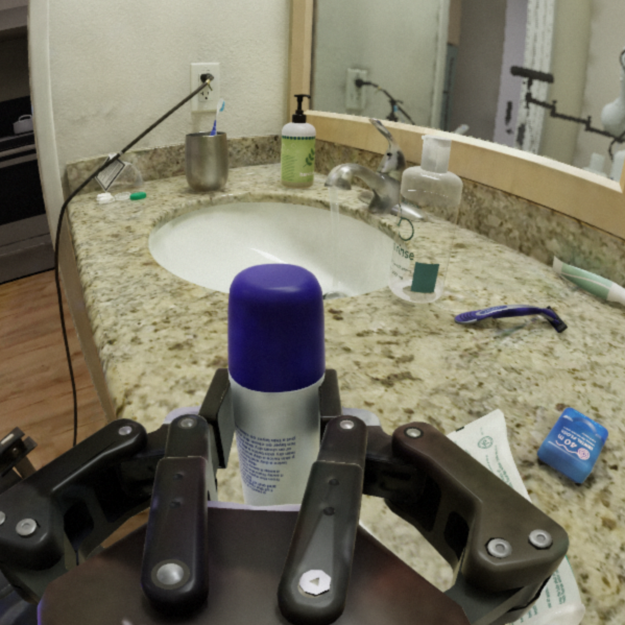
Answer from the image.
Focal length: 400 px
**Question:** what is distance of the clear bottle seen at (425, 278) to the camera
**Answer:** About 37.5 cm.

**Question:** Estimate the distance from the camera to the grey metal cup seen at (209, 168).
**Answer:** About 69.5 cm.

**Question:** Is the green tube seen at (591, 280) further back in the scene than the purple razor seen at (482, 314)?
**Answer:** Yes.

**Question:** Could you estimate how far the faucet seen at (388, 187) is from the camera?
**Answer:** About 63.3 cm.

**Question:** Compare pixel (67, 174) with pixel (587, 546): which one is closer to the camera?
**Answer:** Pixel (587, 546).

